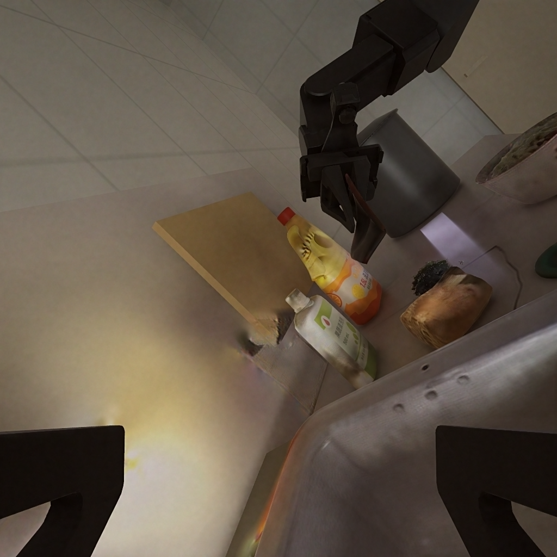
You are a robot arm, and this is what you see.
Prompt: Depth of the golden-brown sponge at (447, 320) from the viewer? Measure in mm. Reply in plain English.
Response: Maybe 347mm.

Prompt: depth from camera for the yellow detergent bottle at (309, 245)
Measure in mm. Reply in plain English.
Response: Somewhere near 643mm.

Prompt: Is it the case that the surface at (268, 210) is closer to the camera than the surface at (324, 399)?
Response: no

